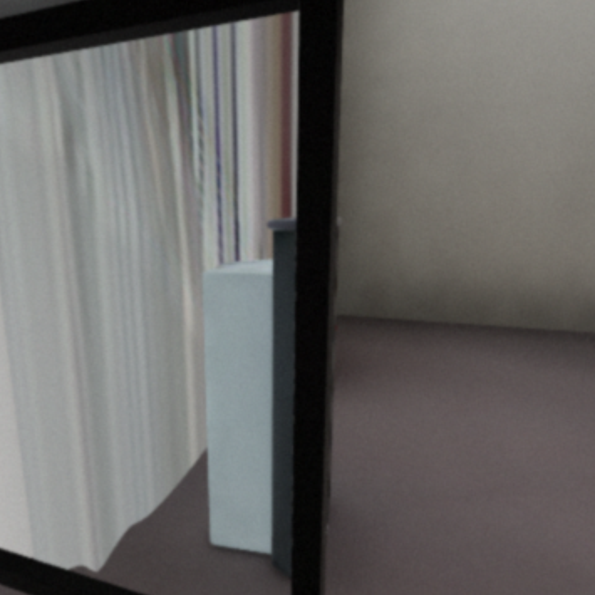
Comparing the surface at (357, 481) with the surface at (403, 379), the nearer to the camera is the surface at (357, 481).
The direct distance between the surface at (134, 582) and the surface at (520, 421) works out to 101.9 centimetres.
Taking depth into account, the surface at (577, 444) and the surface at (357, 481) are 55.7 centimetres apart.
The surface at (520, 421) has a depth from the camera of 124.8 centimetres.
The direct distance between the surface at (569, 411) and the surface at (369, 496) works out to 73.4 centimetres.
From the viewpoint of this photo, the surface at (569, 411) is 132.7 centimetres away.
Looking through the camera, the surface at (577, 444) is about 114.0 centimetres away.
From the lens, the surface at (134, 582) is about 61.9 centimetres away.
